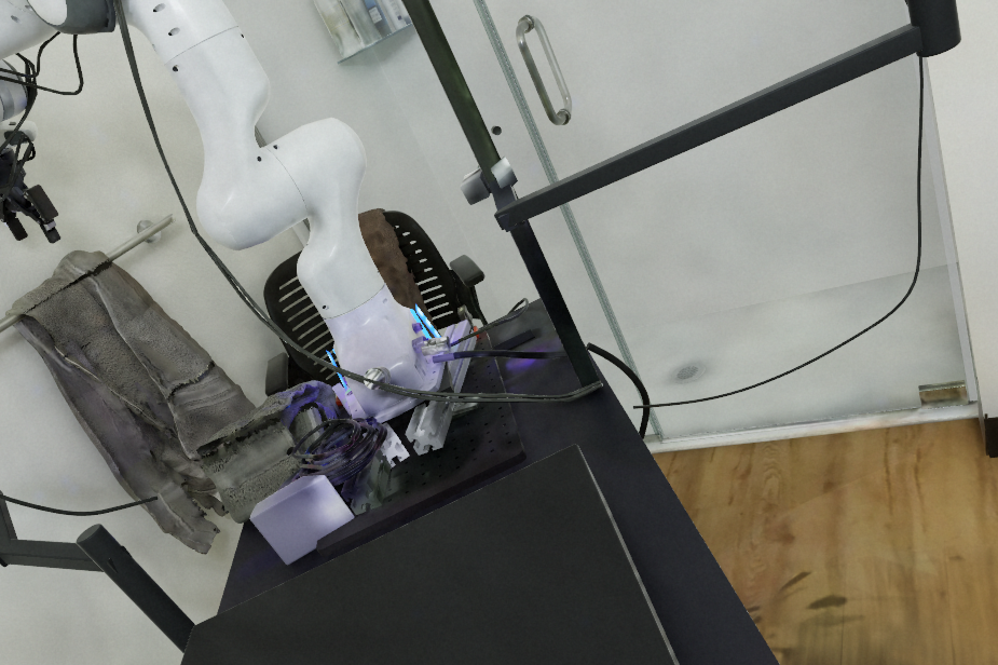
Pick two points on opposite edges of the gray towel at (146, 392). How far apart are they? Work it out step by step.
Physical size ~ 29.6 cm
Endpoints: (93, 443), (199, 344)
Size in the image = sqrt((199 - 93)**2 + (443 - 344)**2) = 145 px
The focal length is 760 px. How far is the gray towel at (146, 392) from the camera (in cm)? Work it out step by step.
Distance = focal length * physical size / size in the image = 760 * 29.6 / 145 = 155.1 cm
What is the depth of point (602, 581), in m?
0.602
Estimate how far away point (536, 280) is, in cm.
96.9
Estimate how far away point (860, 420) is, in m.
1.879
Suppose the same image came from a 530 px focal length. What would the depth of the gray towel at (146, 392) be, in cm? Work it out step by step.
Distance = focal length * physical size / size in the image = 530 * 29.6 / 145 = 108.2 cm
